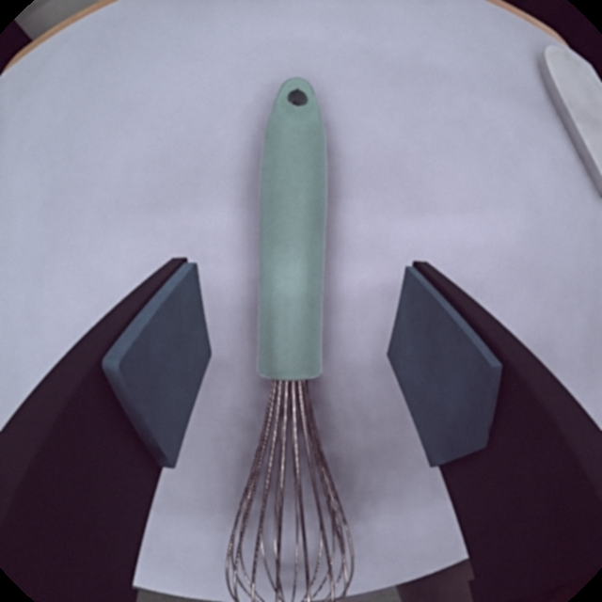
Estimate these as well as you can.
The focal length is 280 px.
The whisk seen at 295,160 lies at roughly 3.4 in from the camera.
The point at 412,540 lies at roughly 4.6 in from the camera.
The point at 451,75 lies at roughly 4.4 in from the camera.
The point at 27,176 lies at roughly 4.0 in from the camera.
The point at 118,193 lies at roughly 4.2 in from the camera.
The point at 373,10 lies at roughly 4.3 in from the camera.
